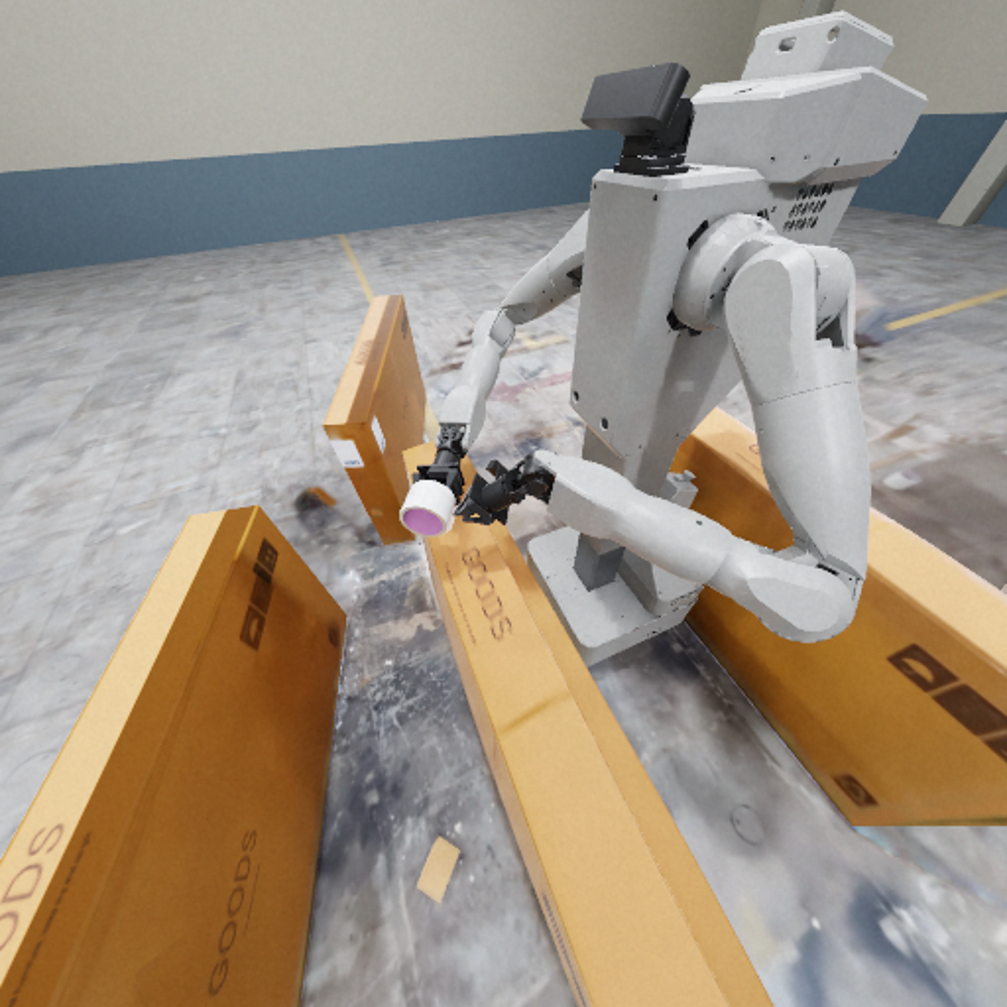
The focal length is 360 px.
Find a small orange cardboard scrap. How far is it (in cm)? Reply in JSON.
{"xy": [439, 882], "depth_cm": 100.7}
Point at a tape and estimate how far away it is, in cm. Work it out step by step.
Pixel: (427, 496)
Opposite edges: (409, 492), (452, 504)
Apparent size = √((452 - 409)² + (504 - 492)²) = 45 px
Actual size ≈ 9.2 cm
Distance from the camera = focal length × actual size / apparent size = 360 × 9.2 / 45 = 73.6 cm
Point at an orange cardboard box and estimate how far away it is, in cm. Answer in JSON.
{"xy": [378, 439], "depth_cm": 141.0}
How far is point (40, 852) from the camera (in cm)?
54.6
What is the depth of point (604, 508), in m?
0.56
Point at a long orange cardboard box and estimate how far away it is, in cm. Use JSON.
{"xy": [543, 726], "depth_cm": 60.1}
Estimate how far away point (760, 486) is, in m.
1.01
